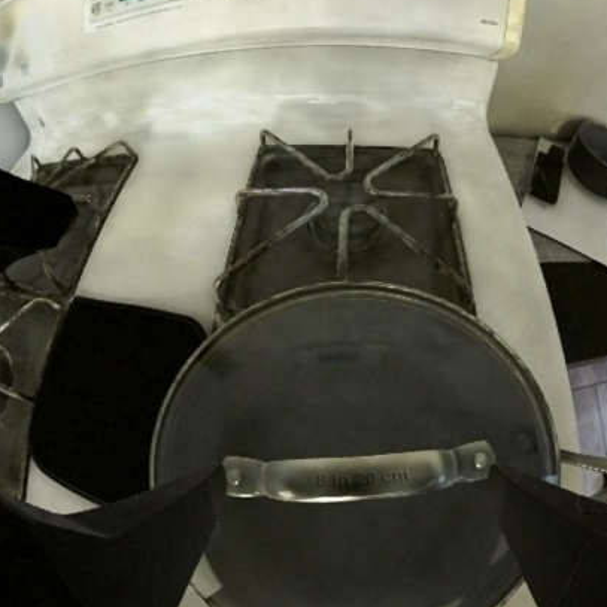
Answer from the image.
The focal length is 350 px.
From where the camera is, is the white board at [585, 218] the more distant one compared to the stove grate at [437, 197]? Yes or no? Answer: Yes
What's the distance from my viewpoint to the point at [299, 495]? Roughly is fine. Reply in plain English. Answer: The camera sees the point at [299, 495] at a depth of 11cm.
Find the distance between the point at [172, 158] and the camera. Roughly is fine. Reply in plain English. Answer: Measured from the camera, the point at [172, 158] is 40cm away.
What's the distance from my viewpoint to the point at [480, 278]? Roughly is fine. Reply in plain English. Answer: The depth at the point at [480, 278] is 29cm.
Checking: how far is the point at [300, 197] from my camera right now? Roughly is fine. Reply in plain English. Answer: The point at [300, 197] sits 38cm from the camera.
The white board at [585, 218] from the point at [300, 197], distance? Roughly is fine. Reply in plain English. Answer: The point at [300, 197] lies at a distance from the white board at [585, 218] of about 52cm.
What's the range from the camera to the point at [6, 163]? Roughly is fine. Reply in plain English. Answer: Seen from the camera, the point at [6, 163] lies at a depth of 45cm.
